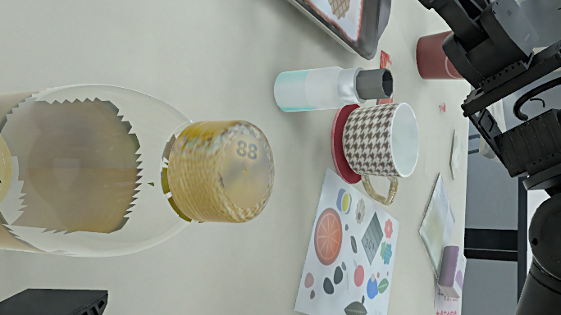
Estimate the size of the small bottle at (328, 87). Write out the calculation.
Real span ~ 10.4 cm
Endpoints: (273, 91), (392, 84)
Span in pixels = sqrt((392 - 273)**2 + (91 - 84)**2) = 119 px
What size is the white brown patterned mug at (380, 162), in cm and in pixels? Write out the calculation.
Real span ~ 10.5 cm
Endpoints: (380, 104), (380, 203)
Span in pixels = 203 - 104 = 99 px
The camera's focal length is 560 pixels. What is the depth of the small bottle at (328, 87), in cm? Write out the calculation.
Depth = focal length * real span / span in pixels = 560 * 10.4 / 119 = 48.9 cm
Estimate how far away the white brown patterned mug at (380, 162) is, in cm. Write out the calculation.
Depth = focal length * real span / span in pixels = 560 * 10.5 / 99 = 59.4 cm
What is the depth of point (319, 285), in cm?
55.6
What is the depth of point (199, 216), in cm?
16.1
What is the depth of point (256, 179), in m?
0.17
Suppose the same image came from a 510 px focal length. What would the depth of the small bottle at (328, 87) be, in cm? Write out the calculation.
Depth = focal length * real span / span in pixels = 510 * 10.4 / 119 = 44.6 cm
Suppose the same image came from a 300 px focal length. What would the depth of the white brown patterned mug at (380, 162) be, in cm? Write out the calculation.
Depth = focal length * real span / span in pixels = 300 * 10.5 / 99 = 31.8 cm
